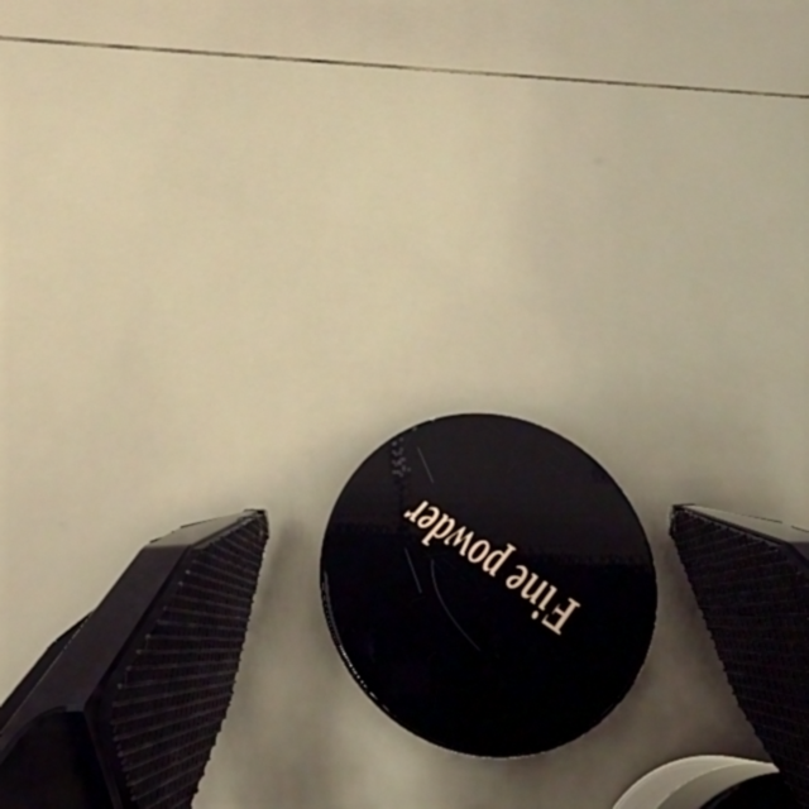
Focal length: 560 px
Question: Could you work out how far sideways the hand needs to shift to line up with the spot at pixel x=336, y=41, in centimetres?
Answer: Just about 3.8 cm to the left.

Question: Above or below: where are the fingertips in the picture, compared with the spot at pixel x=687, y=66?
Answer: In the picture, the fingertips are below the spot at pixel x=687, y=66.

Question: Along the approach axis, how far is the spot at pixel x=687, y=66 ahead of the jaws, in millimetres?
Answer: 132 mm ahead.

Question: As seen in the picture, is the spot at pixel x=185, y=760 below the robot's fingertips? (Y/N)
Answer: Y.

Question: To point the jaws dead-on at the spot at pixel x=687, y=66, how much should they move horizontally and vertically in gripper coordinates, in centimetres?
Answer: You'd move 8.1 cm to the right and 9.5 cm up.

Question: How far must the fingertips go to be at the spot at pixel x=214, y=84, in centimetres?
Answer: About 16.8 cm from the spot at pixel x=214, y=84.

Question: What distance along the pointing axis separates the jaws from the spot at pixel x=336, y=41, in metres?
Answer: Approximately 0.140 m.

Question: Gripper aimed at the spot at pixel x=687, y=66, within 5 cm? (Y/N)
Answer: N

